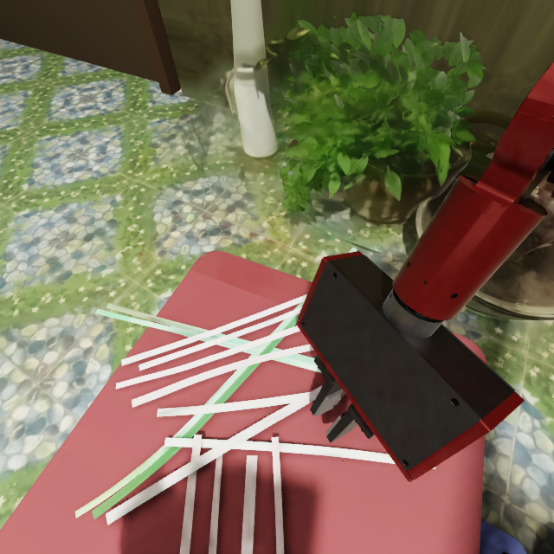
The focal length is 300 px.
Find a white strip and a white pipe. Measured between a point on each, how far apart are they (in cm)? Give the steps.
White strip: at (251, 360), depth ~ 38.5 cm
White pipe: at (263, 142), depth ~ 135.2 cm
Offset in the image plane ~ 71.9 cm
Depth offset = 135.2 - 38.5 = 96.7 cm
Total distance = sqrt(offset in the image plane**2 + depth offset**2) = sqrt(71.9**2 + 96.7**2) = 120.5 cm
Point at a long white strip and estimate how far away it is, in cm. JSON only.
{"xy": [249, 344], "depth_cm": 39.7}
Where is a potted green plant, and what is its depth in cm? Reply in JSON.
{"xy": [383, 161], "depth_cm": 99.4}
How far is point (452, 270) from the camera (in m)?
0.159
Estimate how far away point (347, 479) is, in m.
0.318
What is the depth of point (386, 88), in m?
0.886
